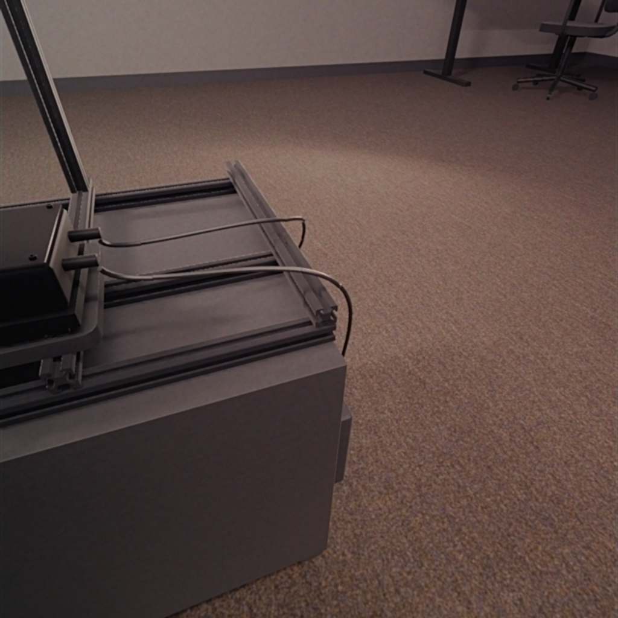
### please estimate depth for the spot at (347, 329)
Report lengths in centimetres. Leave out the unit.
38.3

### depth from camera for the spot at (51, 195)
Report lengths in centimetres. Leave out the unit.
170.6

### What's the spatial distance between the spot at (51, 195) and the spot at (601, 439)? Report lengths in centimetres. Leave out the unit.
206.1

